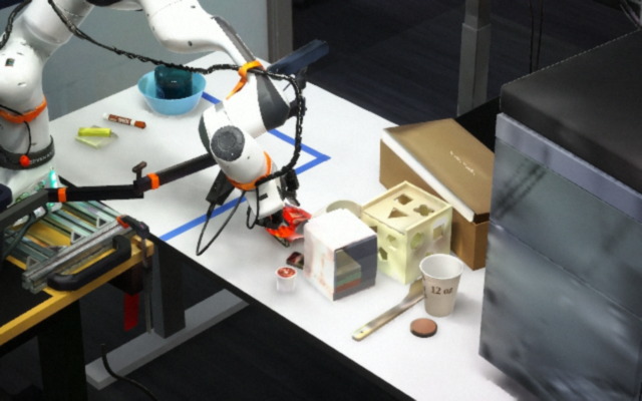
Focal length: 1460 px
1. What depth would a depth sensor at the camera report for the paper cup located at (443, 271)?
3.05 m.
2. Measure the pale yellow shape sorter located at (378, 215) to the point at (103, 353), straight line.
0.67 m.
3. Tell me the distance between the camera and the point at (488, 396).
2.82 m.
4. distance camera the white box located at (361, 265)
3.06 m.
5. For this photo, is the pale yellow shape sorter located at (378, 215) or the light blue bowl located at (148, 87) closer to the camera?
The pale yellow shape sorter.
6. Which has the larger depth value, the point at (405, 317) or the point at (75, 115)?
The point at (75, 115).
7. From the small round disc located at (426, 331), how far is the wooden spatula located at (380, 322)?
0.10 m.
